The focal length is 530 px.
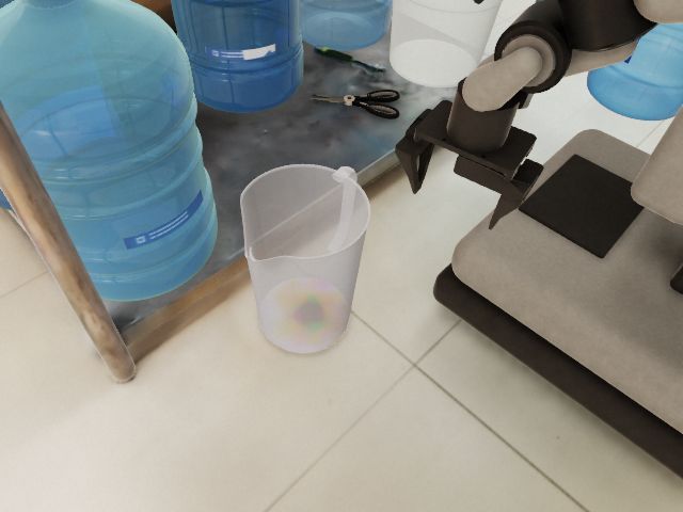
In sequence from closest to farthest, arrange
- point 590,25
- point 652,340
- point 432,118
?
1. point 590,25
2. point 432,118
3. point 652,340

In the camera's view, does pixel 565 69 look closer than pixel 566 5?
No

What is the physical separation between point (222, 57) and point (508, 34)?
0.766 metres

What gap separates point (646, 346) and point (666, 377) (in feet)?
0.145

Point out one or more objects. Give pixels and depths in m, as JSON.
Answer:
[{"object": "black handled scissors", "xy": [362, 102], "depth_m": 1.185}, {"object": "table leg", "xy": [46, 234], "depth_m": 0.579}, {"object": "clear plastic pitcher", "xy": [287, 235], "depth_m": 0.892}]

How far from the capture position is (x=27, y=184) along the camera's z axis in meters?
0.529

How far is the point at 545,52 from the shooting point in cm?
39.3

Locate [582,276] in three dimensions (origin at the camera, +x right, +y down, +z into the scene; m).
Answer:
(0.354, 0.031, 0.775)

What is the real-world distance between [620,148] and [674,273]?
30.5 cm

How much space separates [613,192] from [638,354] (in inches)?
12.21

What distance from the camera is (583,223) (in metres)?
0.837

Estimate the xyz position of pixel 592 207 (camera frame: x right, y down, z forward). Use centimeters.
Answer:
(41.1, -7.9, 86.2)

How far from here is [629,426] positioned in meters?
0.745

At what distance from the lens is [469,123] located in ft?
1.541

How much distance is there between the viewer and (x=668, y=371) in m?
0.684

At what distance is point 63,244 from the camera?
0.604 metres

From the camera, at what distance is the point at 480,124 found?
1.526 feet

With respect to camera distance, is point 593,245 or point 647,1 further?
point 593,245
